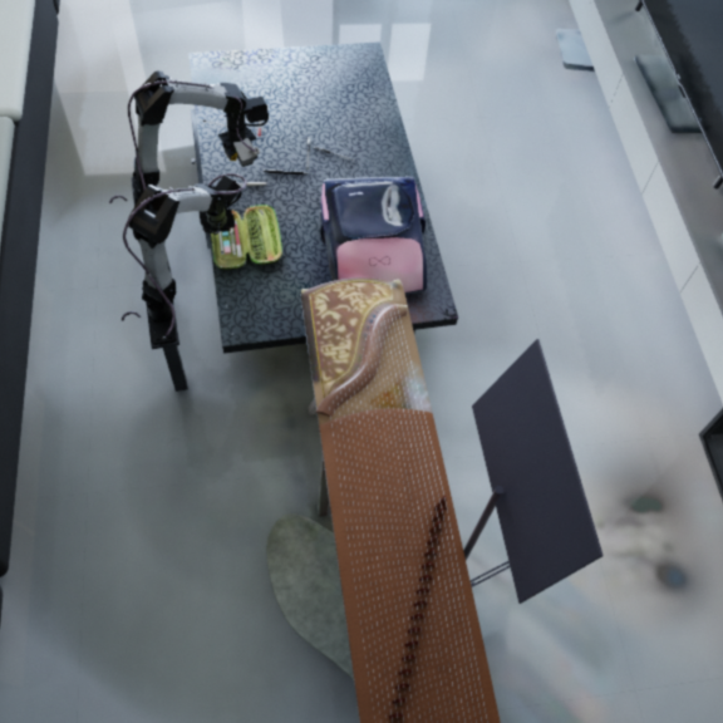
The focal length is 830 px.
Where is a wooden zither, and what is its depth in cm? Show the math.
Location: (392, 565)
Opposite edges: (331, 518), (450, 494)
Apparent size = √((450 − 331)² + (518 − 494)²) = 121 px
Actual size ≈ 30.0 cm
Distance from the camera = focal length × actual size ÷ apparent size = 830 × 30.0 ÷ 121 = 205.8 cm
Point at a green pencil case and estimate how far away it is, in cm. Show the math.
Location: (264, 244)
Opposite edges: (212, 241), (279, 233)
Apparent size = √((279 − 212)² + (241 − 233)²) = 67 px
Actual size ≈ 21.5 cm
Distance from the camera = focal length × actual size ÷ apparent size = 830 × 21.5 ÷ 67 = 266.3 cm
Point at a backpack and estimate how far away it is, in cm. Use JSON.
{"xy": [360, 241], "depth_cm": 248.8}
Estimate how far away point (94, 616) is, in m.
2.430
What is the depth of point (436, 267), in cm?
266.1
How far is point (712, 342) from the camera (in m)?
2.804
